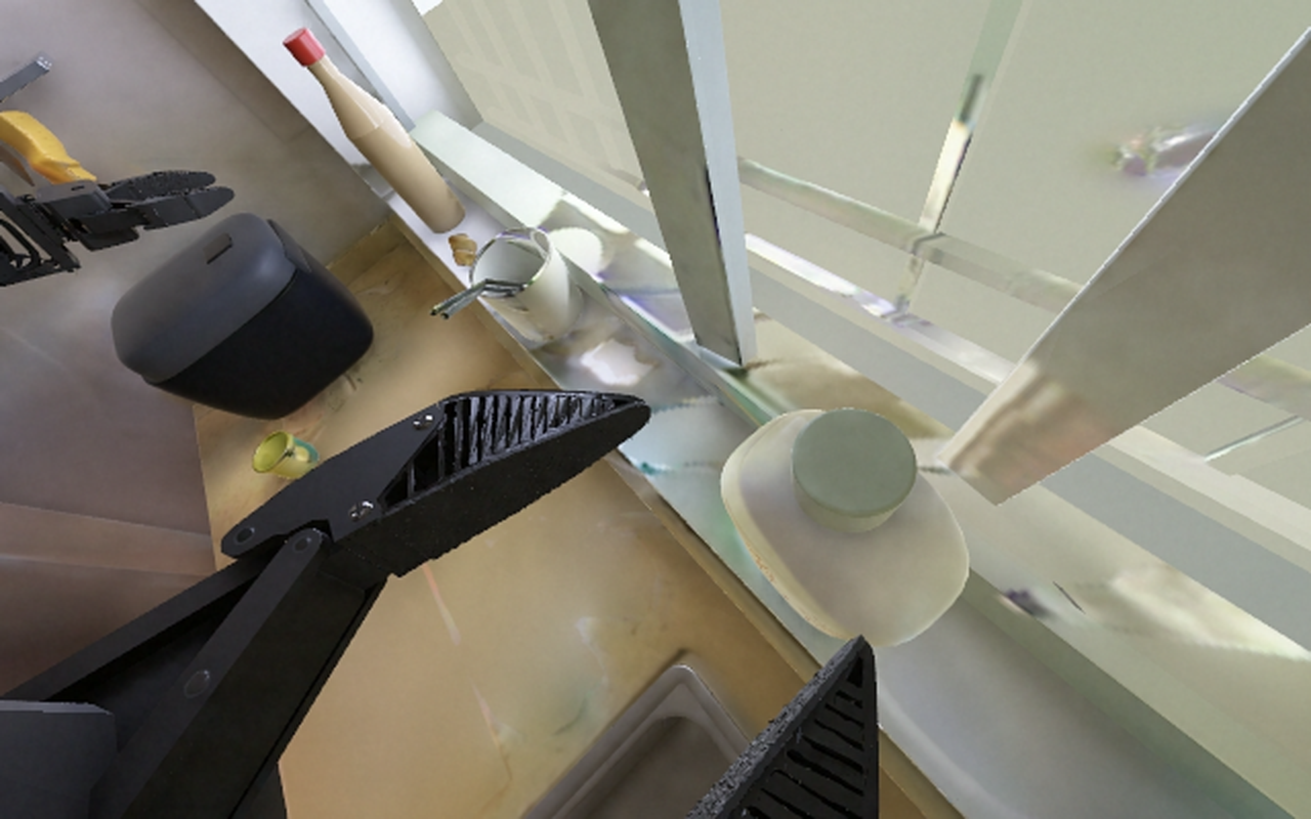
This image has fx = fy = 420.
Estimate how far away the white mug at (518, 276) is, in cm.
44.5
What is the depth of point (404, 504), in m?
0.09
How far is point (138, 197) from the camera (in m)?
0.54
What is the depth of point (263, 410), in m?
0.72
